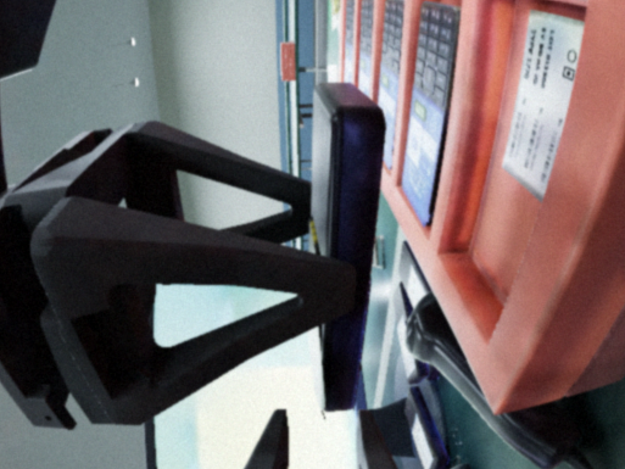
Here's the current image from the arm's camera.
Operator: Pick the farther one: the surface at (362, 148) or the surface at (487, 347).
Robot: The surface at (487, 347) is the more distant one.
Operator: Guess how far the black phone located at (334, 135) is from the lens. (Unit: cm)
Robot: Roughly 8.9 cm from the viewpoint.
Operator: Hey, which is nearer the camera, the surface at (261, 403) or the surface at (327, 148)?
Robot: It looks like the surface at (327, 148) is nearer.
